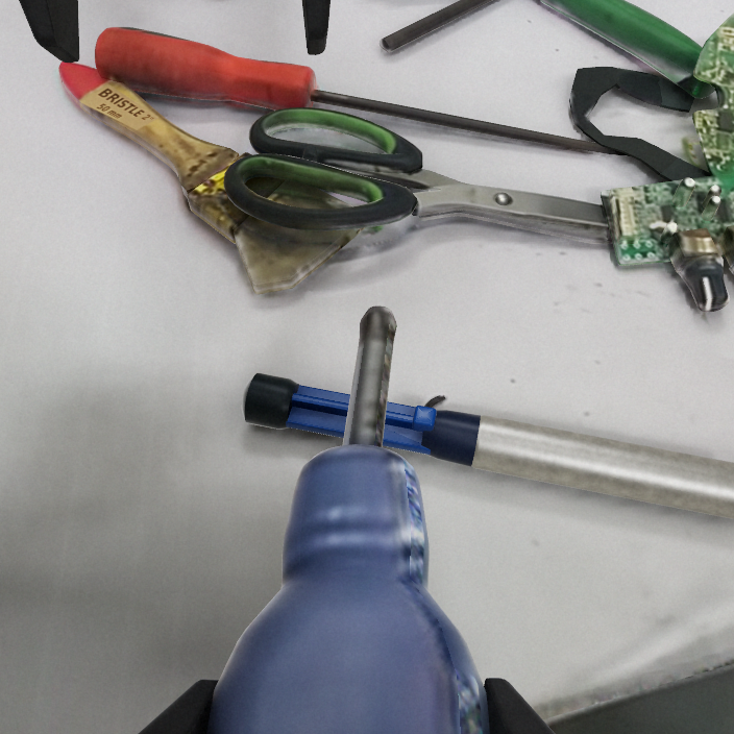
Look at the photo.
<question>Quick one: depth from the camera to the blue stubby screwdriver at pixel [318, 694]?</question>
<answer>0.09 m</answer>
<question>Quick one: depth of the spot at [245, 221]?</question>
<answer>0.29 m</answer>
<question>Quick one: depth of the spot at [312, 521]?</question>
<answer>0.11 m</answer>
